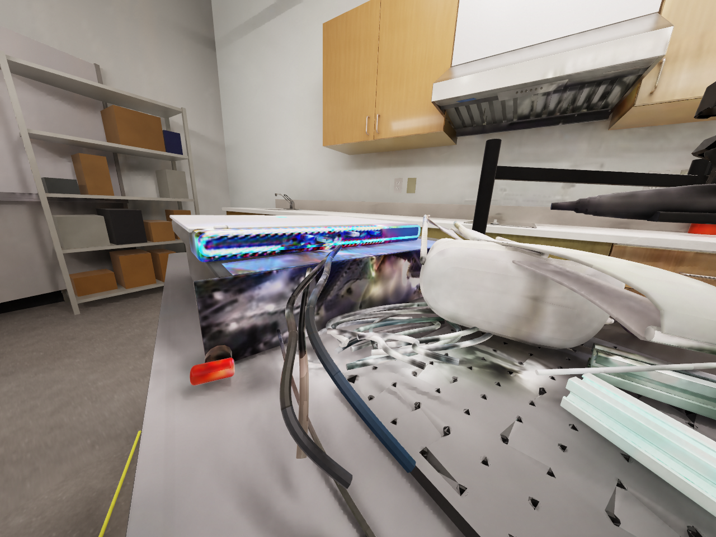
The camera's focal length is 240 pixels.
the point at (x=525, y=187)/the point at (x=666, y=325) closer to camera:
the point at (x=666, y=325)
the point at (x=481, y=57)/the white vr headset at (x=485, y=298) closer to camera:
the white vr headset at (x=485, y=298)
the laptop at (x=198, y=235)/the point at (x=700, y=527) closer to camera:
the point at (x=700, y=527)
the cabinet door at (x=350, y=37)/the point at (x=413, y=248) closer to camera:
the point at (x=413, y=248)
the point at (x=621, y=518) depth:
4.8 inches
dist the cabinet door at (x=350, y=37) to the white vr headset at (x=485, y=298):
79.0 inches
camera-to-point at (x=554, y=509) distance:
4.8 inches
